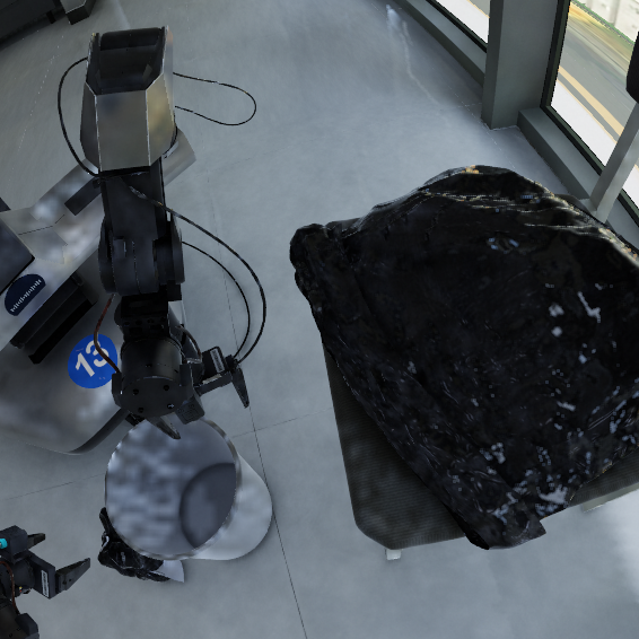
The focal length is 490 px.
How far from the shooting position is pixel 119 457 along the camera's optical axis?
695 mm

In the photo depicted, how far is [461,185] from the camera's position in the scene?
526mm

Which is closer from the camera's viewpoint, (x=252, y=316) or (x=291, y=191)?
(x=252, y=316)

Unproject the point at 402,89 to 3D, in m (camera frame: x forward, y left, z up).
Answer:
(1.444, -0.258, 0.741)

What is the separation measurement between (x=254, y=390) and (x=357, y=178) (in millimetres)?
621

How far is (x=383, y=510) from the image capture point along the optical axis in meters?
0.399

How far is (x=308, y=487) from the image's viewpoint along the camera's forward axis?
2.830 ft

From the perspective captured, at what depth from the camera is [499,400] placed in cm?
40.7

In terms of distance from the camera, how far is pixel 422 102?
1395mm

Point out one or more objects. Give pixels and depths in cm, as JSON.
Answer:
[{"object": "grey trash bin", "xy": [159, 518], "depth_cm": 78.3}, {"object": "black bag", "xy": [466, 288], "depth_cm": 44.9}]

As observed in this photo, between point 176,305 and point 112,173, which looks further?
point 176,305

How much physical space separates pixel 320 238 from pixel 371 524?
0.979 ft

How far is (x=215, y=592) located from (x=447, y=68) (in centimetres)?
165.1

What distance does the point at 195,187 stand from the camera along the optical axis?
1334 millimetres

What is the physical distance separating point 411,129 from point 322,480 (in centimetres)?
100.0

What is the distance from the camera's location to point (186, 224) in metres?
1.263

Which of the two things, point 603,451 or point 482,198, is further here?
point 482,198

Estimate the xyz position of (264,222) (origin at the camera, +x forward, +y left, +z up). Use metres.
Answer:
(1.216, 0.138, 0.244)
